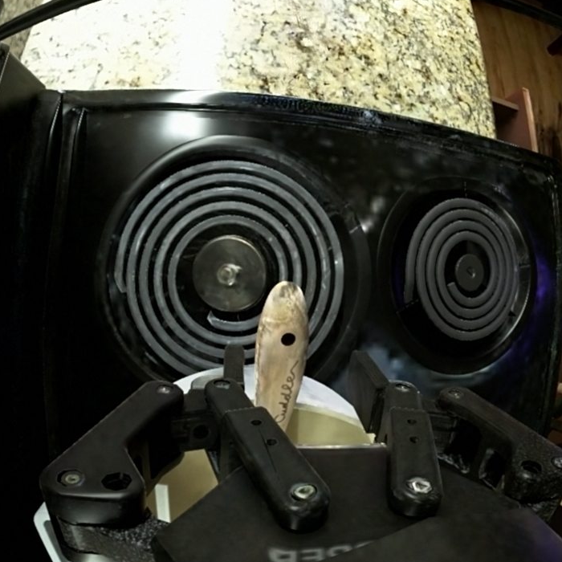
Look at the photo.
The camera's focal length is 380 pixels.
checking depth order, the spot at pixel (481, 81) or the wooden spatula at pixel (281, 386) nearer the camera? Answer in a sentence.
Answer: Between the wooden spatula at pixel (281, 386) and the spot at pixel (481, 81), the nearer to the camera turns out to be the wooden spatula at pixel (281, 386).
distance camera the spot at pixel (242, 437)
Round it. Answer in a sentence.
Answer: The photo places the spot at pixel (242, 437) at a depth of 3 inches.
Between the spot at pixel (461, 426) and the spot at pixel (91, 18), which is nearer the lens? Answer in a sentence.
Answer: Looking at the spot at pixel (91, 18) and the spot at pixel (461, 426), the camera sits closer to the spot at pixel (461, 426).
Give an estimate of the distance between the spot at pixel (91, 18) and the wooden spatula at pixel (281, 386). Round it. Answer in a sentence.
Answer: The 3D distance between the spot at pixel (91, 18) and the wooden spatula at pixel (281, 386) comes to 19 inches.
